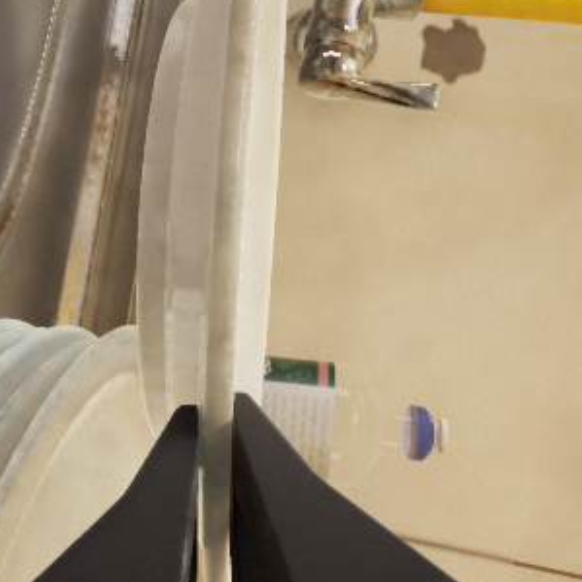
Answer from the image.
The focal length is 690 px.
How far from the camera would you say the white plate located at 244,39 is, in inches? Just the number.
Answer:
3.6
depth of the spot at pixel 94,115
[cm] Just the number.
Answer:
44.0
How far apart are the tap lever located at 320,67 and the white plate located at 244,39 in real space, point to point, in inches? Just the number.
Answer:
12.2
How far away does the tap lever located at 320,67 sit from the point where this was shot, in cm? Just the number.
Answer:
38.5
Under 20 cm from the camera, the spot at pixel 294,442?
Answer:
Nope
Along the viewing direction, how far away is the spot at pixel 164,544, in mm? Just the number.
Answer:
65
